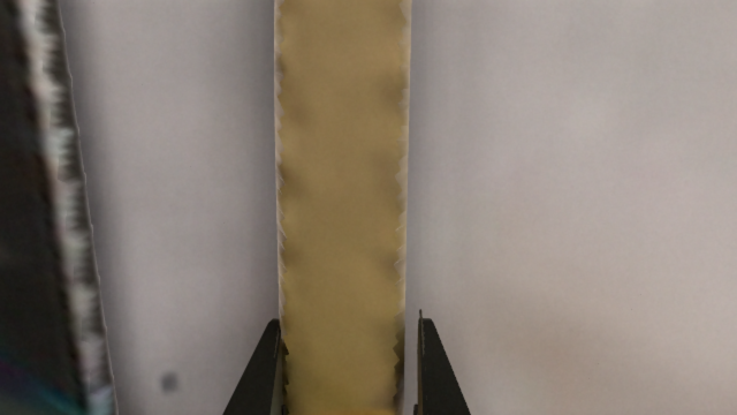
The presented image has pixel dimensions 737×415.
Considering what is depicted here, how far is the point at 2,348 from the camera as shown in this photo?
0.390ft

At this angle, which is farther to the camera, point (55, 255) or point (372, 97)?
point (55, 255)

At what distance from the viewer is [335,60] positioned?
0.092 meters

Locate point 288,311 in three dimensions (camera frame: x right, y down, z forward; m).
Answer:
(-0.009, 0.012, 0.099)

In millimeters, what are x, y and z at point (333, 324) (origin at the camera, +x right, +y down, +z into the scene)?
(-4, 13, 99)

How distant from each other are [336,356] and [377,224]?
1.6 centimetres

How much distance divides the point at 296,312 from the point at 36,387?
0.148 ft

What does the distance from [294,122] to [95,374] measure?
52 mm

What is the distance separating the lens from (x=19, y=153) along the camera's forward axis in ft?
0.368

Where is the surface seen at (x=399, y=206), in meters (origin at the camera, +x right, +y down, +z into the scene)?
(0.003, 0.000, 0.097)

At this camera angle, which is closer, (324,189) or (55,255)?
(324,189)

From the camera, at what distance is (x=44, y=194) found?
0.373 feet

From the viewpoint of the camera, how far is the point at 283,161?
9.5cm

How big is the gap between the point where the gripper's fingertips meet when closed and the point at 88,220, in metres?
0.039

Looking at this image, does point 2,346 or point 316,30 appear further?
point 2,346

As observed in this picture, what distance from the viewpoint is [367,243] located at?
0.097m

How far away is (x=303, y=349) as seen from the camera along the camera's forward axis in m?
0.100

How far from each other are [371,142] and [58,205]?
1.81 inches

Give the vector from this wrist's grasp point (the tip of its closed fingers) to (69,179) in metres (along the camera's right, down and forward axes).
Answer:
(-0.037, -0.018, 0.006)

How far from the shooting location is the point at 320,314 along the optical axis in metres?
0.099

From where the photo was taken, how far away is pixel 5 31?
0.356 ft
